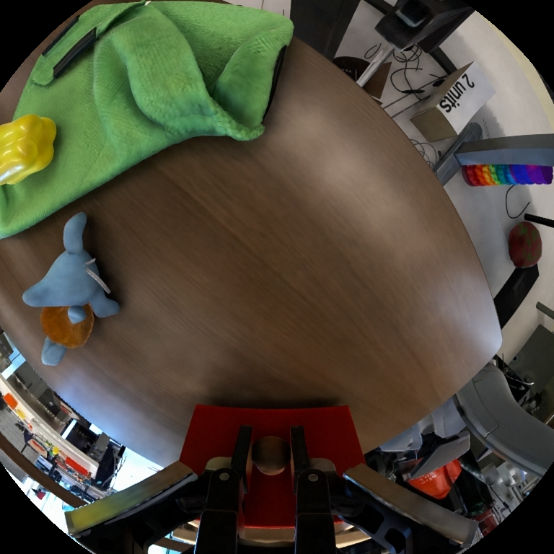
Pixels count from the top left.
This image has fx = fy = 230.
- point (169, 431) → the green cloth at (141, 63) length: 29.2 centimeters
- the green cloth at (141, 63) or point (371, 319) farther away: Point (371, 319)
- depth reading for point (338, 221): 11.3 centimeters
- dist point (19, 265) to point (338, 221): 28.3 centimeters
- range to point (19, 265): 12.0 centimeters
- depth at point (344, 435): 12.2 centimeters
